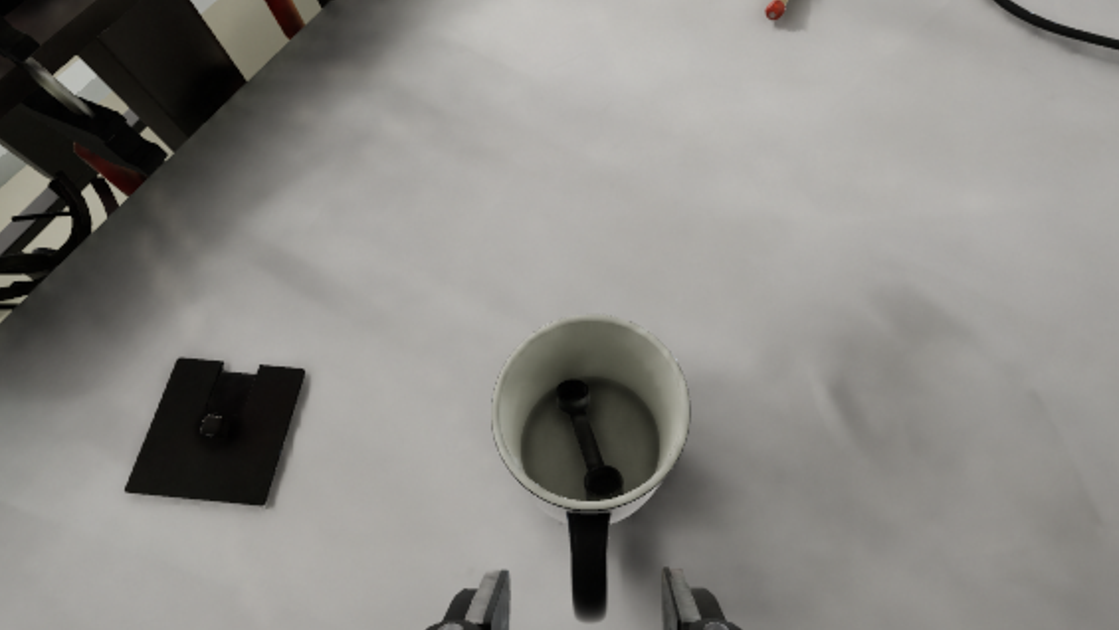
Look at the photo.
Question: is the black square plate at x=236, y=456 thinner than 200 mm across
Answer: Yes.

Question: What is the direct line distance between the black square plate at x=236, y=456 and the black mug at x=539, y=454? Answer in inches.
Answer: Approximately 6.6 in.

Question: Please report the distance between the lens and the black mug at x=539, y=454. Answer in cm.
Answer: Approximately 32.6 cm.

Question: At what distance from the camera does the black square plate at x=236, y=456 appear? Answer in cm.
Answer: Approximately 33.0 cm.

